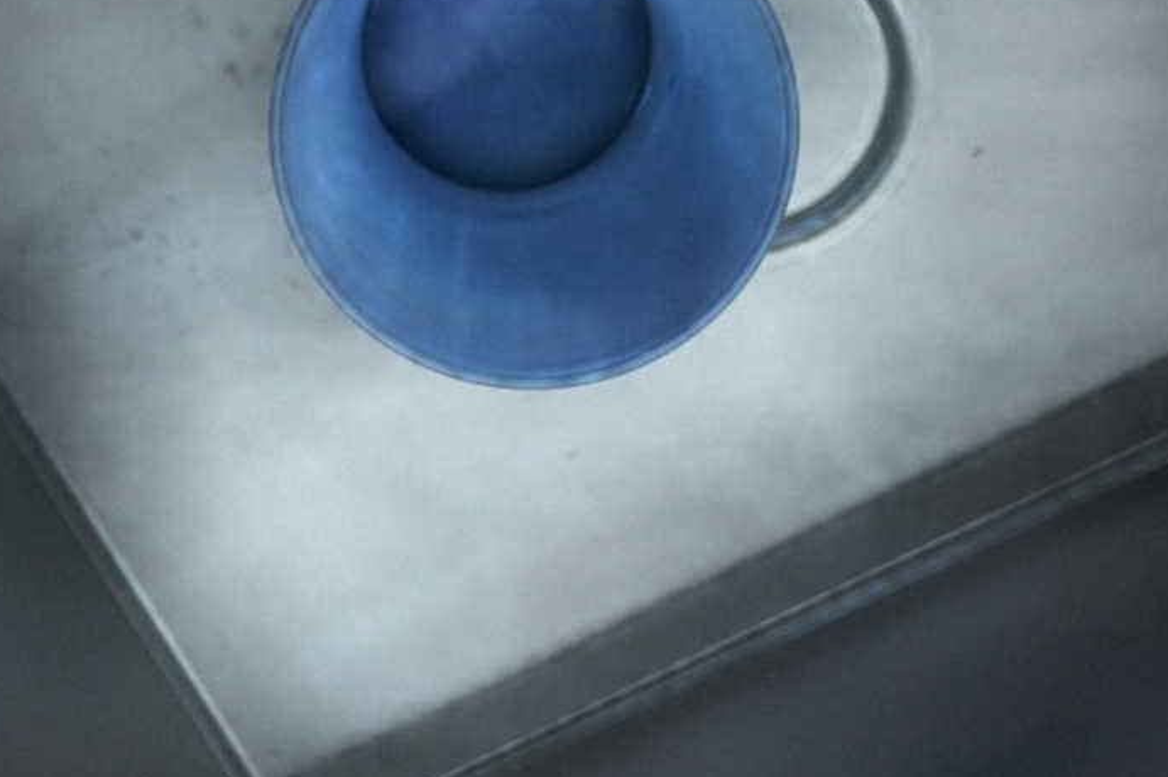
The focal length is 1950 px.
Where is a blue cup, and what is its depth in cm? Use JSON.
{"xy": [460, 141], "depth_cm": 24.1}
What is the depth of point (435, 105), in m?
0.239
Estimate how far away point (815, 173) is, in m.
0.245
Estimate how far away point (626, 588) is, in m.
0.262
